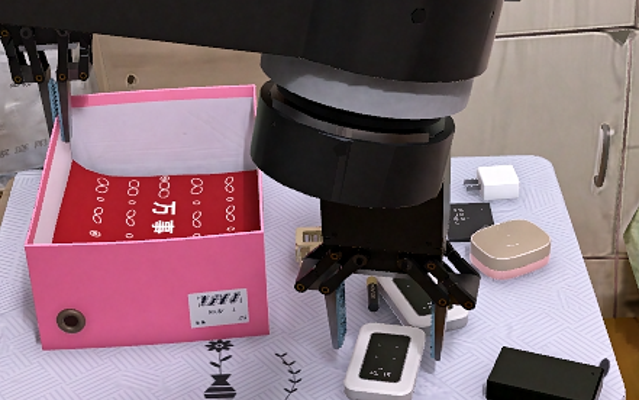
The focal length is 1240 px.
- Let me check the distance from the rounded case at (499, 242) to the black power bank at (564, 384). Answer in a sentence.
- My estimate is 19.9 cm.
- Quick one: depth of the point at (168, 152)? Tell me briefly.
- Depth: 130.1 cm.
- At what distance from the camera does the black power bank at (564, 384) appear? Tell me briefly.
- Looks like 98.5 cm.
